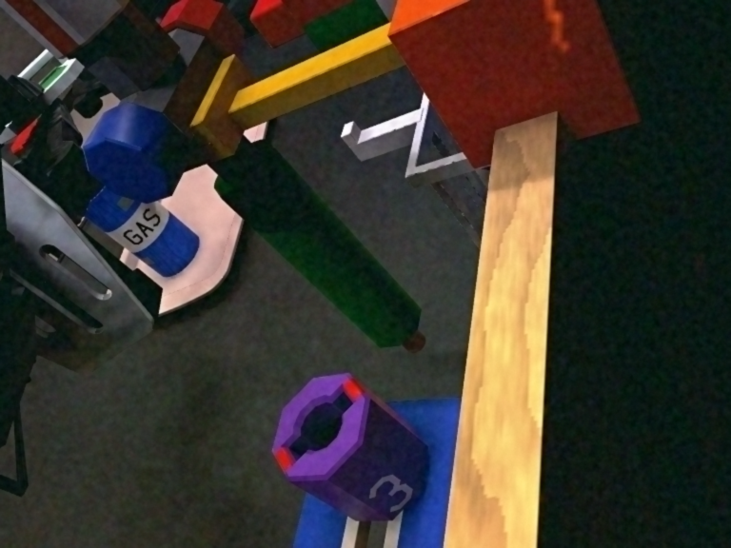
Operator: Which is closer to the camera if you compare the surface at <710, 490> and the surface at <564, 407>? Answer in a sentence.
Robot: It looks like the surface at <564, 407> is nearer.
Operator: Report the depth value at the surface at <523, 214>. In millimetres, please. Tell me briefly.
Robot: Estimated at 104 mm.
Operator: I'd like the distance from the camera to the surface at <123, 372>. In millimetres, please. Tell me briefly.
Robot: Looks like 487 mm.
